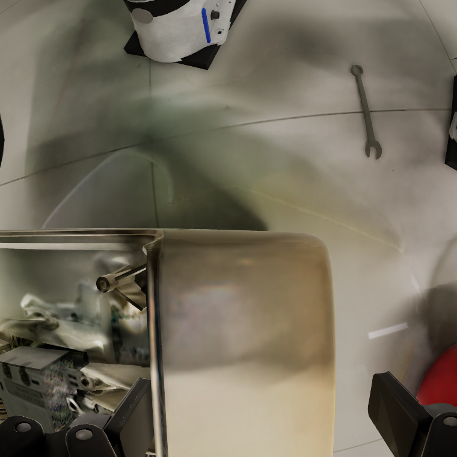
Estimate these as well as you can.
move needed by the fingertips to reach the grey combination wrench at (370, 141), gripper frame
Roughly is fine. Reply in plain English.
Approximately 7 in to the right, 8 in up and 12 in forward.

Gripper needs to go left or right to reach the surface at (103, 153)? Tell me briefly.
Left, I think.

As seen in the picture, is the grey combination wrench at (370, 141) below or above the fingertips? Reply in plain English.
The grey combination wrench at (370, 141) appears above the fingertips in the picture.

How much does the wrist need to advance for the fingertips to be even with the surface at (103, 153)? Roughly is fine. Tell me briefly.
The surface at (103, 153) is 12 in ahead.

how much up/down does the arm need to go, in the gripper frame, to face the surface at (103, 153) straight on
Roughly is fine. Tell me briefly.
Target offset 8 in up.

